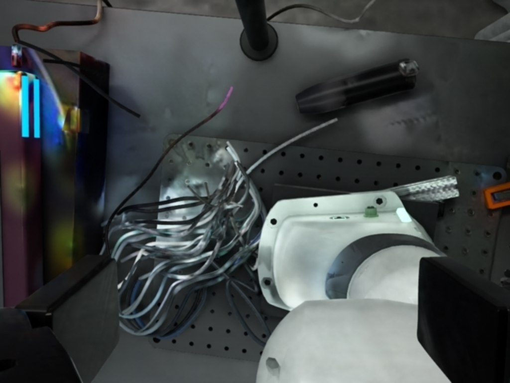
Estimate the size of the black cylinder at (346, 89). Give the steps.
Physical size ≈ 15.1 cm
Edge pixels: (296, 103), (418, 71)
Size in pixels = √((418 - 296)² + (103 - 71)²) = 126 px
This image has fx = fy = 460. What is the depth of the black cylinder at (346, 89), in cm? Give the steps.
Depth = focal length · physical size / size in pixels = 460 · 15.1 / 126 = 55.1 cm
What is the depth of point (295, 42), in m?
0.623
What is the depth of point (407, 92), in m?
0.617
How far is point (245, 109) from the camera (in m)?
0.637
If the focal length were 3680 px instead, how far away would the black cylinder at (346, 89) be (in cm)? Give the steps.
Depth = focal length · physical size / size in pixels = 3680 · 15.1 / 126 = 441.0 cm
